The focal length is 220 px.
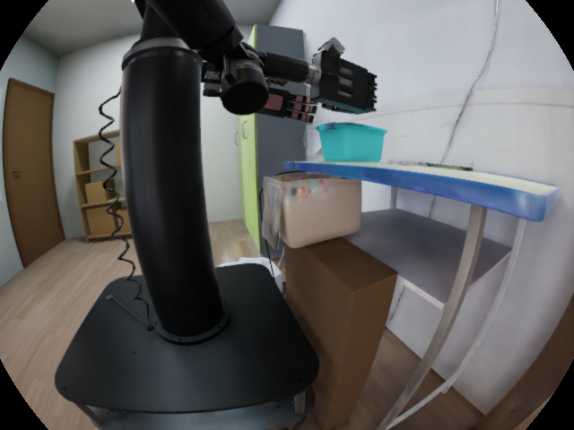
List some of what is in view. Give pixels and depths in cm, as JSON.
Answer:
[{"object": "wardrobe", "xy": [253, 122], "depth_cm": 146.3}, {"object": "teal plastic bin", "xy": [357, 139], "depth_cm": 56.5}, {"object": "open rectangular box", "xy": [291, 198], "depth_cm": 41.6}]

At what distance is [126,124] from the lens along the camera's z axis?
0.286 metres

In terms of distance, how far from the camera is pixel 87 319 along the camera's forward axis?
0.388 metres

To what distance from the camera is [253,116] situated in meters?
1.447

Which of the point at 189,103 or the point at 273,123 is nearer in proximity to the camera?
the point at 189,103

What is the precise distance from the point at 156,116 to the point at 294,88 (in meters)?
1.418

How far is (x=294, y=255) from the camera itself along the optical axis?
52.7 cm

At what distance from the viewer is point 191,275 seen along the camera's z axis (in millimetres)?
383

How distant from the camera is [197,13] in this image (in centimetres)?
16.5

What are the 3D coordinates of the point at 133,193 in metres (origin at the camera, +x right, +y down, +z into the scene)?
(-0.264, -0.038, 0.316)

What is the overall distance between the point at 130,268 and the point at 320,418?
1.712 m

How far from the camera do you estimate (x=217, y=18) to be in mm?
183

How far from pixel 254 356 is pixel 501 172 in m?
0.739

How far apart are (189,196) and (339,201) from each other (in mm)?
295

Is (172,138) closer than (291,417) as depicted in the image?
Yes

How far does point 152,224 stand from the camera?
0.330m

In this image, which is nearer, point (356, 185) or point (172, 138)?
point (172, 138)

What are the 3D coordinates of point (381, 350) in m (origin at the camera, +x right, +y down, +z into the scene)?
(0.399, 0.573, 0.752)
